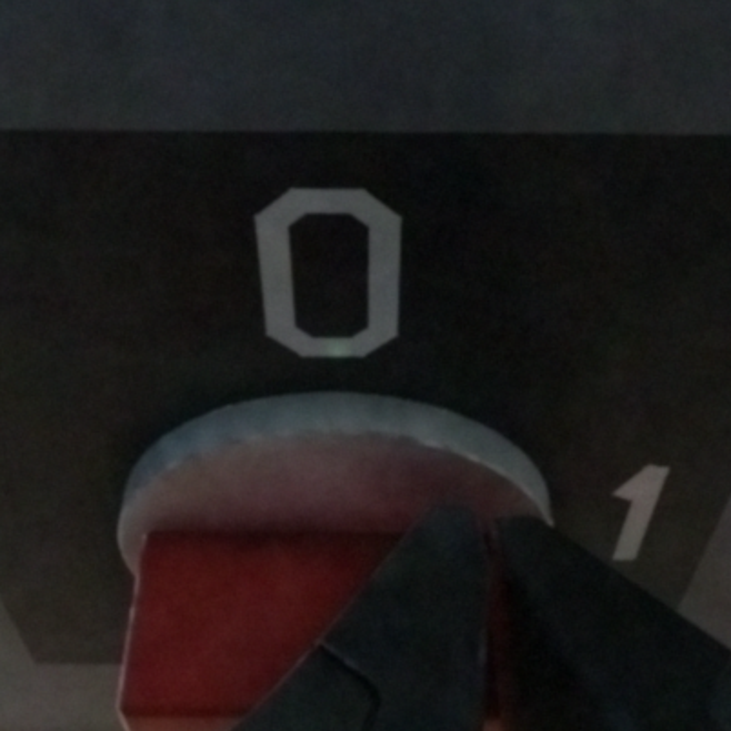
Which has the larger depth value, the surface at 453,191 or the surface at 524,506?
the surface at 524,506
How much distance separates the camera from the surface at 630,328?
0.097 metres
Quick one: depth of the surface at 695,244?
0.089 metres
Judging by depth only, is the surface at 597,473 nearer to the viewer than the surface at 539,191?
no
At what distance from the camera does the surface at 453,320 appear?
0.097 metres
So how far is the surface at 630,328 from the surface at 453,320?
0.016 metres
